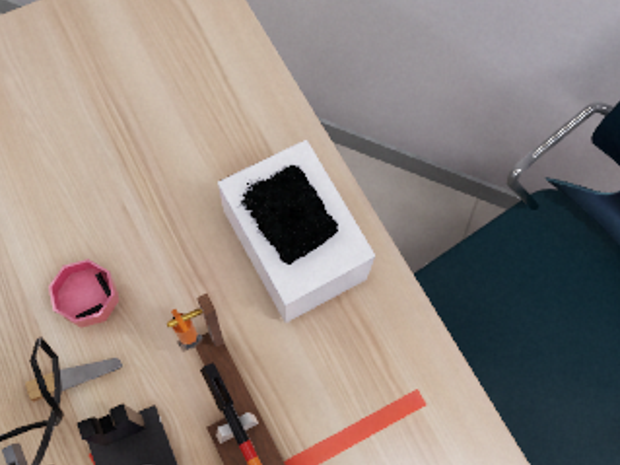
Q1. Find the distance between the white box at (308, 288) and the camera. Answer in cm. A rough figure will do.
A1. 69

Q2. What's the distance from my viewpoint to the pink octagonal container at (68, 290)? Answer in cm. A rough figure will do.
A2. 75

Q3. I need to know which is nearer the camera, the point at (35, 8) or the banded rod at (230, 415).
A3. banded rod at (230, 415)

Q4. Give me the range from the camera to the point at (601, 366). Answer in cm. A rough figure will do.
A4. 112

